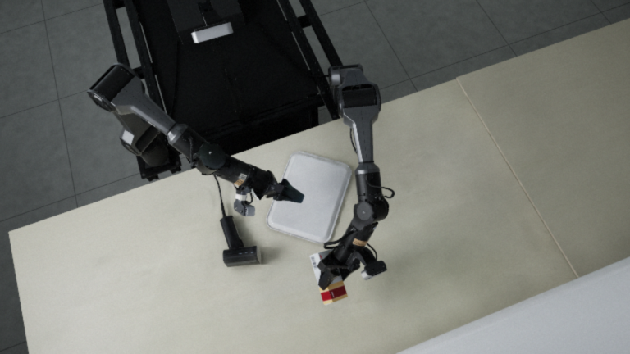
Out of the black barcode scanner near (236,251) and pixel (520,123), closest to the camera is the black barcode scanner near (236,251).
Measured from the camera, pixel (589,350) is 0.12 m away.
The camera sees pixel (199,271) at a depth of 1.23 m.
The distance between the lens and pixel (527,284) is 1.19 m.
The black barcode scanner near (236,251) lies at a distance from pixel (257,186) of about 0.24 m.
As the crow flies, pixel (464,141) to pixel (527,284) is 0.45 m.
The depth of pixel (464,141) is 1.37 m.
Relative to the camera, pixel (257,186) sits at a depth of 1.05 m.
